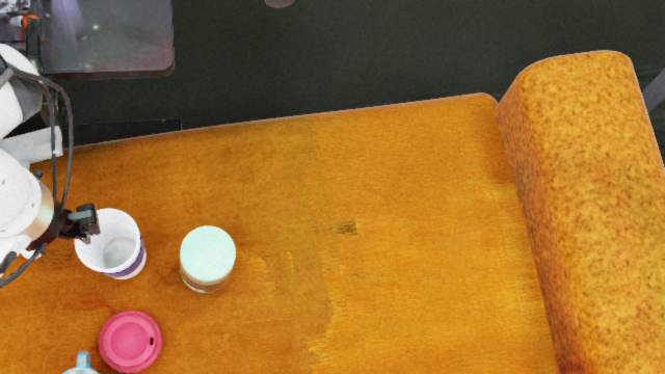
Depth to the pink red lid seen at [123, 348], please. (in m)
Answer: The pink red lid seen at [123, 348] sits about 1.45 m away.
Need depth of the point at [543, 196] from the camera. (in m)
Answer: 1.49 m.
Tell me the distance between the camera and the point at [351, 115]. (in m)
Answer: The point at [351, 115] sits about 1.65 m away.
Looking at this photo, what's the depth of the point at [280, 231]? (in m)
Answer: It's about 1.54 m away.
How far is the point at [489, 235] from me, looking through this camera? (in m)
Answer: The depth is 1.57 m.
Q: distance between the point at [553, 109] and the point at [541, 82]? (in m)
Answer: Looks like 0.05 m.
